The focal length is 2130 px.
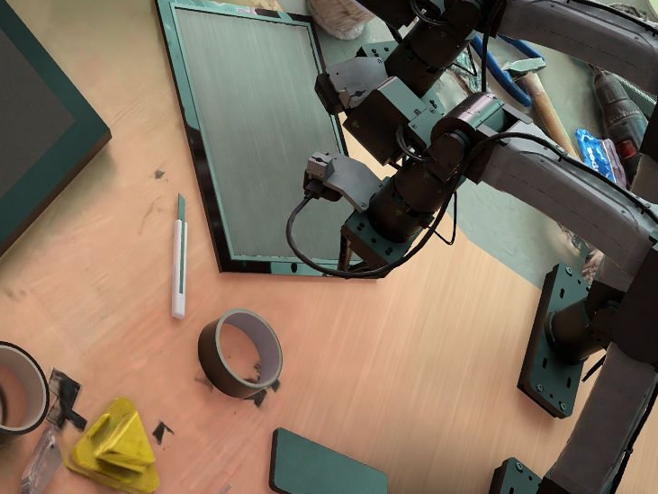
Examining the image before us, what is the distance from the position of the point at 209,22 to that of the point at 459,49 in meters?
0.28

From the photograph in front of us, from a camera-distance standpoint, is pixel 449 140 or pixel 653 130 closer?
pixel 449 140

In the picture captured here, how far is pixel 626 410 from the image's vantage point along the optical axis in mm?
2087

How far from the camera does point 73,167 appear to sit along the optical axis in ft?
6.83

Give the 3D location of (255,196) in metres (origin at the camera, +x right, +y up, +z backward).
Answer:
(-0.078, 0.053, -2.249)

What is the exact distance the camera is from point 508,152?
2.02m

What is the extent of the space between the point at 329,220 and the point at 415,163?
0.24m

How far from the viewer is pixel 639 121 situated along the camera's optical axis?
2745mm

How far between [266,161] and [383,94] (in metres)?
0.24

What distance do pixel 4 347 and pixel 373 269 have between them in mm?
412

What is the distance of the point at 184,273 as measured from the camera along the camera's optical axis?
2.14 m

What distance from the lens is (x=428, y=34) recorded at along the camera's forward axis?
223.6 cm

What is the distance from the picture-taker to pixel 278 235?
224.9cm

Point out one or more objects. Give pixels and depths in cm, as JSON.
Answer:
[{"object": "blue handled pliers", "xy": [498, 77], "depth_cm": 265.7}, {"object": "white utility knife", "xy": [177, 272], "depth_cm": 213.4}, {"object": "yellow triangular block", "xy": [106, 453], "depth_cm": 197.3}, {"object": "phone", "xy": [342, 481], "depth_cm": 216.9}, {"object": "hammer", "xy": [541, 97], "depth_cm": 268.5}]

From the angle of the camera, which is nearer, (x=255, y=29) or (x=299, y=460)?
(x=299, y=460)

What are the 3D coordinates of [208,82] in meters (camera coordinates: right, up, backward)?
(-0.129, 0.176, -2.271)

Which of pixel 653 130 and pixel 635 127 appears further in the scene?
pixel 635 127

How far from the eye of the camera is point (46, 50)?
2.12 metres
